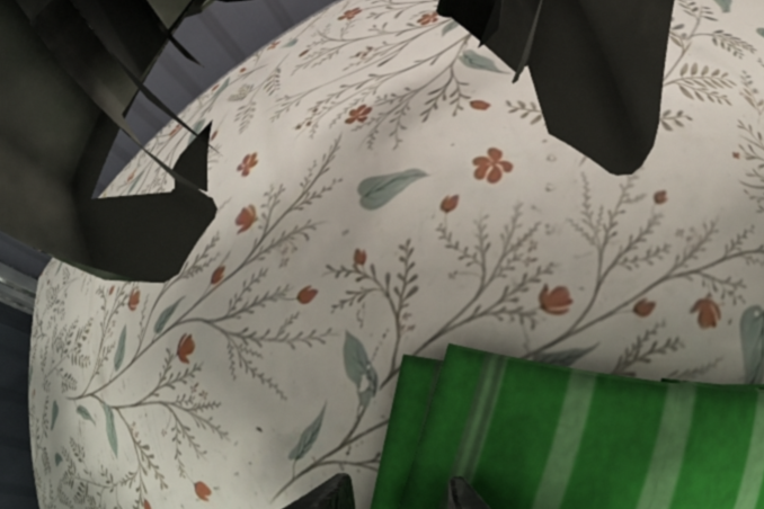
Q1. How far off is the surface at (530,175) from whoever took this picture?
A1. 0.141 m.

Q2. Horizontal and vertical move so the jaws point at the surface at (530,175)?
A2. 0.047 m right, 0.089 m up.

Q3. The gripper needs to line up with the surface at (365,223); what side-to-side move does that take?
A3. 0.020 m left.

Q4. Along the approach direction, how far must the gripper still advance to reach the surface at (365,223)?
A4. 0.077 m.

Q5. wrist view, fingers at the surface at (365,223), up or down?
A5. Up.

